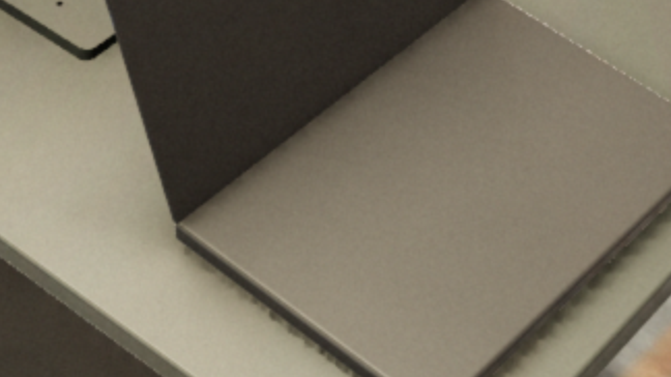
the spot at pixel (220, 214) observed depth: 126 cm
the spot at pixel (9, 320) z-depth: 192 cm
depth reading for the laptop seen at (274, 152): 130 cm
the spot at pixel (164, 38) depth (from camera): 118 cm
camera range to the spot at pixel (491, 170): 129 cm
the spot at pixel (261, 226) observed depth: 125 cm
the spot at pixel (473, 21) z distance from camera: 139 cm
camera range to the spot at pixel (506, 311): 120 cm
